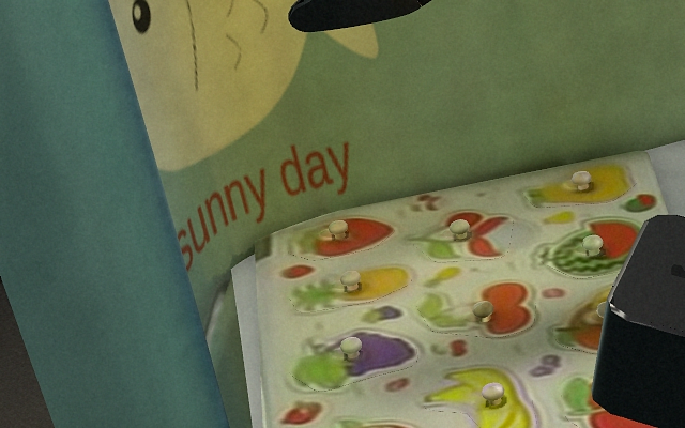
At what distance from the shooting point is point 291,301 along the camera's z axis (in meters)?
1.15

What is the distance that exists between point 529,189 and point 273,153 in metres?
0.15

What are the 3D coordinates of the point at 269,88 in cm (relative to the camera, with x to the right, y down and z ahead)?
(-4.2, -7.2, 118.9)

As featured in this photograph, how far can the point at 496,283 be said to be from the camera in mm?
1116

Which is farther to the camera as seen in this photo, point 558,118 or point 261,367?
point 558,118

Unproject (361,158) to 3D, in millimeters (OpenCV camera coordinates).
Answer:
(11, -33, 1220)

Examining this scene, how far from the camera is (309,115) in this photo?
1.20 metres

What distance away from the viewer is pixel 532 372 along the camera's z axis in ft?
3.38

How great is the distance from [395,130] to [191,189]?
0.424 ft

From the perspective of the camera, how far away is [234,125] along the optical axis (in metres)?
1.19

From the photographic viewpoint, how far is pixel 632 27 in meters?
1.20

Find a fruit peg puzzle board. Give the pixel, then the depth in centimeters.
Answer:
[278,347], 110.5 centimeters

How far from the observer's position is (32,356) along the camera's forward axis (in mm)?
503

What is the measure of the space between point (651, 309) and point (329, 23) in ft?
1.44

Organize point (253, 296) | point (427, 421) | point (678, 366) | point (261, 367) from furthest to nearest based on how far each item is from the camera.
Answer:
point (253, 296)
point (261, 367)
point (427, 421)
point (678, 366)

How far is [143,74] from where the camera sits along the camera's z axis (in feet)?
3.69

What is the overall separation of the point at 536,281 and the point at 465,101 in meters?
0.14

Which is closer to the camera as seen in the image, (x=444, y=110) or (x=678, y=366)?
(x=678, y=366)
